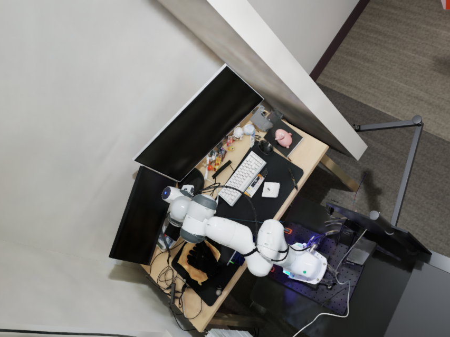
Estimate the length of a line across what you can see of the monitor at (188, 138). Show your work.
Actual size ≈ 70.8 cm
Edge pixels: (157, 171), (245, 81)
Size in pixels = √((245 − 157)² + (171 − 81)²) = 126 px
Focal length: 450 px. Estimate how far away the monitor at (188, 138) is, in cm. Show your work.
Distance = focal length × actual size ÷ size in pixels = 450 × 70.8 ÷ 126 = 252.9 cm
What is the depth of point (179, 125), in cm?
241.2
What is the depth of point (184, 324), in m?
2.801
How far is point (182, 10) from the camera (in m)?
2.174
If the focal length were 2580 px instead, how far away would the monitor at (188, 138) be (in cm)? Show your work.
Distance = focal length × actual size ÷ size in pixels = 2580 × 70.8 ÷ 126 = 1449.7 cm
